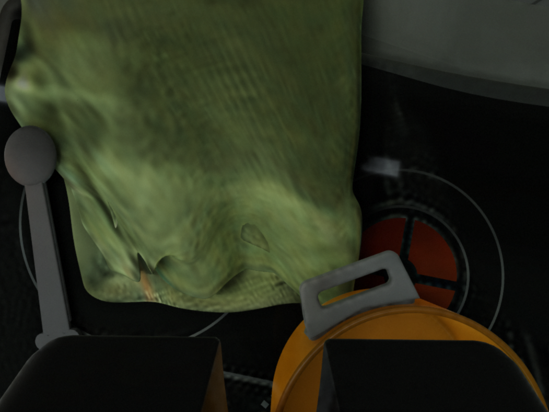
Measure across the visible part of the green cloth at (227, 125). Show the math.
True span ≈ 14.7 cm
Edges: (19, 124), (359, 126)
Span in the image = √((359 - 19)² + (126 - 124)²) = 340 px
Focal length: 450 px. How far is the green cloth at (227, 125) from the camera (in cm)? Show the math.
Depth = focal length · true span / span in the image = 450 · 14.7 / 340 = 19.5 cm
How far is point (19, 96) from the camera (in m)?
0.196
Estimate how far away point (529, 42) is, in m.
0.202
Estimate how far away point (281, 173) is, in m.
0.180
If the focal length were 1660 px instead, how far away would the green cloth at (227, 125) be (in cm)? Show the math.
Depth = focal length · true span / span in the image = 1660 · 14.7 / 340 = 71.8 cm
